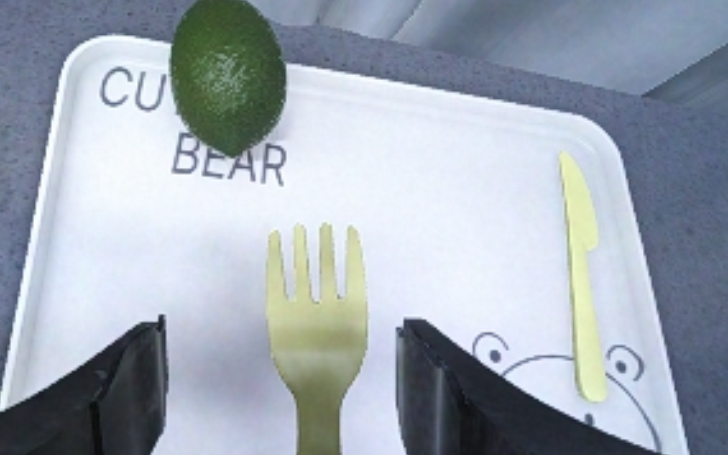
> closest to cam between the light yellow fork at pixel 318,356 and the dark green fruit at pixel 205,77?
Options: the dark green fruit | the light yellow fork
the light yellow fork
> Can you see whether the light yellow knife at pixel 578,295 or the spot at pixel 146,54 is farther from the camera?
Options: the spot at pixel 146,54 | the light yellow knife at pixel 578,295
the light yellow knife at pixel 578,295
> The spot at pixel 88,185 — depth?
Options: 40.6cm | 18.1cm | 27.2cm
27.2cm
> What's the 3D distance the dark green fruit at pixel 205,77 to the spot at pixel 126,417?
Options: 131.5cm | 71.4cm | 21.0cm | 38.7cm
21.0cm
> Please determine whether the spot at pixel 568,348 is closer to the camera than the spot at pixel 126,417.
Options: Yes | No
No
